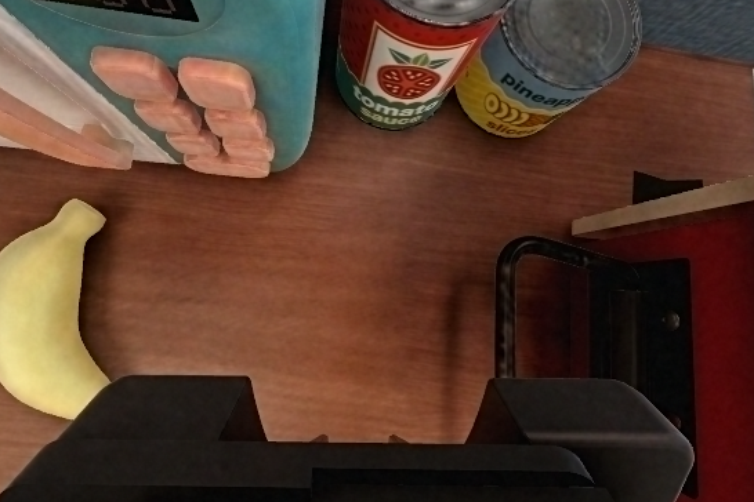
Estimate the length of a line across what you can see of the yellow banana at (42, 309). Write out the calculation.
Physical size ≈ 7.6 cm
Edge pixels: (40, 227), (45, 412)
Size in the image = √((45 - 40)² + (412 - 227)²) = 185 px
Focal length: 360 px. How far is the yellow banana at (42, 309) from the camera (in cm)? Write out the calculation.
Distance from the camera = focal length · physical size / size in the image = 360 · 7.6 / 185 = 14.8 cm
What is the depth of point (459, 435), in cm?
18.3
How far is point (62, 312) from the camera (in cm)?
15.3
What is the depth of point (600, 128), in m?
0.208
